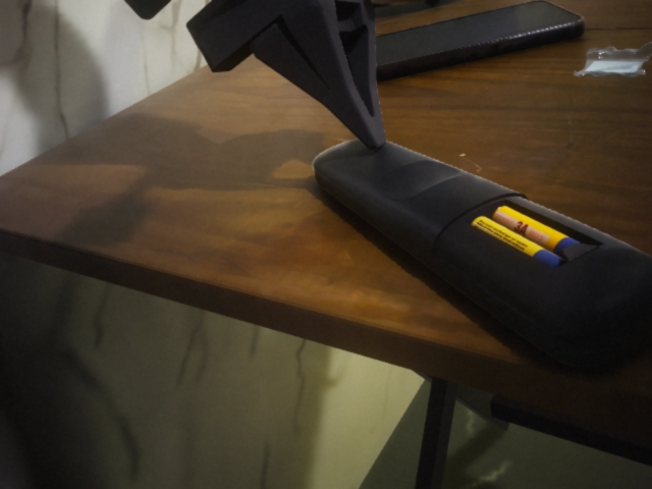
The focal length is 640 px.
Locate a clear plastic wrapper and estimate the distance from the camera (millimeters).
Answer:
[611, 61], 423 millimeters

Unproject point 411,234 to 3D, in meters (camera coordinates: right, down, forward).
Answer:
(0.036, -0.004, 0.268)

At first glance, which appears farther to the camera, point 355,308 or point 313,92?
point 313,92

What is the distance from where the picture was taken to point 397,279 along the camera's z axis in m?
0.267

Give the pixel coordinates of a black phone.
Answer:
[496,36]

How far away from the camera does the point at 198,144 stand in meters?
0.439

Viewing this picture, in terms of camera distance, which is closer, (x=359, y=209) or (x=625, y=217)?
(x=625, y=217)

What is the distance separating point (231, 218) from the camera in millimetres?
339

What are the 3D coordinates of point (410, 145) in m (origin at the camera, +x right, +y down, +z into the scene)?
(0.049, -0.058, 0.375)

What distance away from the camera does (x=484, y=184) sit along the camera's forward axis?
27.4 centimetres

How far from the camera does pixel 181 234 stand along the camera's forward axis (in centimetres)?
33.4

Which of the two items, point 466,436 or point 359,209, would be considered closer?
point 359,209

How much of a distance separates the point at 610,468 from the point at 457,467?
0.789 feet

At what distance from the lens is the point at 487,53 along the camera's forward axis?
473 mm

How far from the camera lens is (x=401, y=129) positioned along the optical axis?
39.6cm

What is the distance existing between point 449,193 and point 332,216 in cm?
7.1

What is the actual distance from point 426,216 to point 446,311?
0.139 ft

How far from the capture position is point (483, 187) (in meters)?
0.271

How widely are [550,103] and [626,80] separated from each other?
2.06 inches
